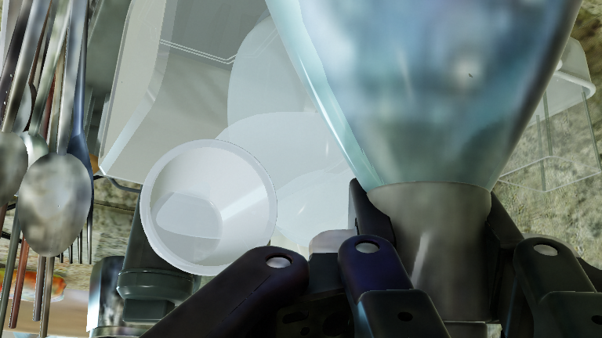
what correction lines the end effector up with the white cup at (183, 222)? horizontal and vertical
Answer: 11.5 centimetres left, then 11.8 centimetres down
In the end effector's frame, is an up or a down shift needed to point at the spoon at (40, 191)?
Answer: Down
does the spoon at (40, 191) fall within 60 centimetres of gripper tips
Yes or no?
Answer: Yes
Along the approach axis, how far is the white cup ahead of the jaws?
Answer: 22.5 centimetres
